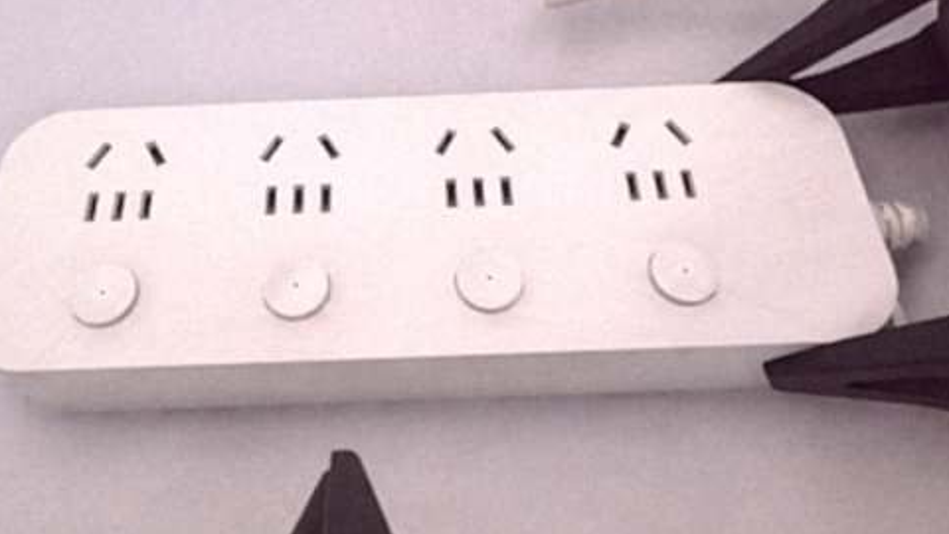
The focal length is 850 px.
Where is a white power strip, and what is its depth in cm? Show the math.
Pixel: (600, 260)
Edge pixels: (439, 95), (450, 397)
Size in the image = √((450 - 439)² + (397 - 95)²) = 302 px
Physical size ≈ 7.2 cm
Depth = focal length × physical size / size in the image = 850 × 7.2 / 302 = 20.3 cm
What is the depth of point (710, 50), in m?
0.257
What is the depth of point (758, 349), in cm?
17.8
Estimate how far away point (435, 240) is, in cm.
19.1
